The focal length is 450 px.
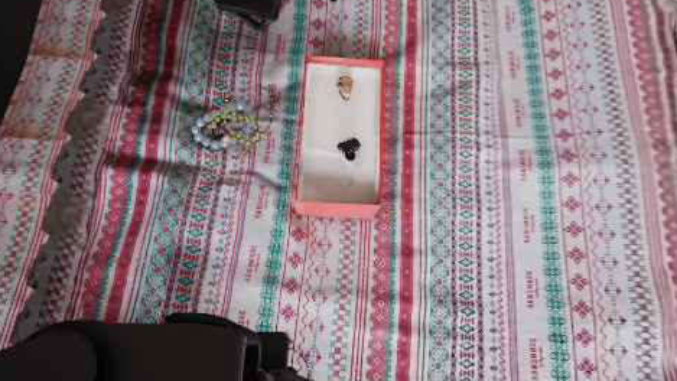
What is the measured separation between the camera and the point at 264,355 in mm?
333

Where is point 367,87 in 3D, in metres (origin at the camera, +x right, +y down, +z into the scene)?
(0.036, -0.128, 0.558)

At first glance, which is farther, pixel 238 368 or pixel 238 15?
pixel 238 15

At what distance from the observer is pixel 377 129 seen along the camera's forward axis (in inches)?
20.91

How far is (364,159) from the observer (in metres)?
0.529

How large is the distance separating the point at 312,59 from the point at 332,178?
0.148 metres

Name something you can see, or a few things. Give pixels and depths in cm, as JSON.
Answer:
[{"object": "light blue bead bracelet", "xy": [205, 119], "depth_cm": 56.0}, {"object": "red box", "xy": [335, 194], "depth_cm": 51.5}, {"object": "light green bead bracelet", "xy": [259, 121], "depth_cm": 56.7}]

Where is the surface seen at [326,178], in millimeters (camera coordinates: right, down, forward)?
(-13, -14, 520)

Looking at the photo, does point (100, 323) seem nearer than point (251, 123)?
Yes

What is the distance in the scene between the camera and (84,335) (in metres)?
0.224

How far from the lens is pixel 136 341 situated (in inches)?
9.21

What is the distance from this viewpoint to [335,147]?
20.93 inches

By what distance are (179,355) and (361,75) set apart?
41.6cm

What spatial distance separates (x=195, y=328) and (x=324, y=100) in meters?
0.364

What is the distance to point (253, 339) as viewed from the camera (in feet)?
0.937

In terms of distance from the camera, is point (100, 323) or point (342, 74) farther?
point (342, 74)

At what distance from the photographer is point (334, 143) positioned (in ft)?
1.749

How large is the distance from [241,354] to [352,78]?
39.0cm
